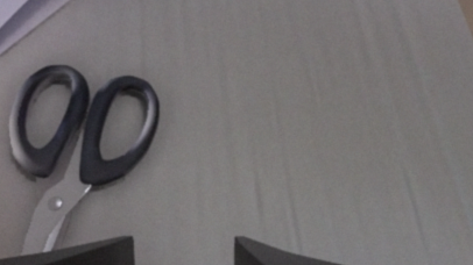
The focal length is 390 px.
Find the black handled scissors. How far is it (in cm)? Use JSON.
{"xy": [75, 163], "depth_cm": 16.2}
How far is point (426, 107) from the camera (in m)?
0.18
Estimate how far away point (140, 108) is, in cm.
17.9
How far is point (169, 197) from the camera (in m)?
0.16
